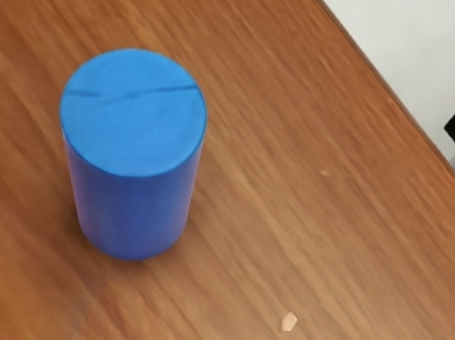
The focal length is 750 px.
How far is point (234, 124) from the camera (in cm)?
22.9
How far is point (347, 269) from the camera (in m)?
0.222
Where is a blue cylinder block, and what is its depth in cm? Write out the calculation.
Position in the image: (107, 129)
Edge pixels: (68, 165), (203, 141)
Size in pixels = √((203 − 68)² + (165 − 141)²) = 137 px
Physical size ≈ 3.0 cm
Distance from the camera = focal length × physical size ÷ size in pixels = 750 × 3.0 ÷ 137 = 16.4 cm
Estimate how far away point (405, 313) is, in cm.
22.2
